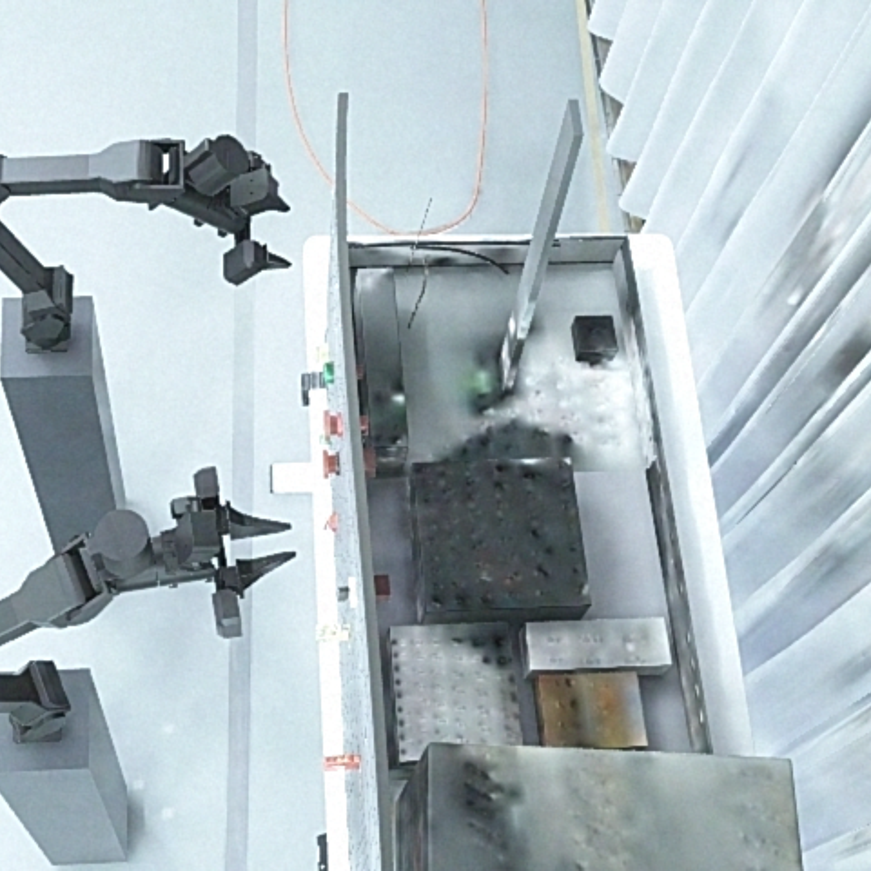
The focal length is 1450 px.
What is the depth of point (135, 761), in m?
2.818
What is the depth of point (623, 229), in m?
3.385
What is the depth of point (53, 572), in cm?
158.4
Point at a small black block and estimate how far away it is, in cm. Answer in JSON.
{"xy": [585, 334], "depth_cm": 224.6}
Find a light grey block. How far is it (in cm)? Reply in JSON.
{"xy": [619, 650], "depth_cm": 202.2}
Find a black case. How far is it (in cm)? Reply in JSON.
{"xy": [470, 552], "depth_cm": 203.7}
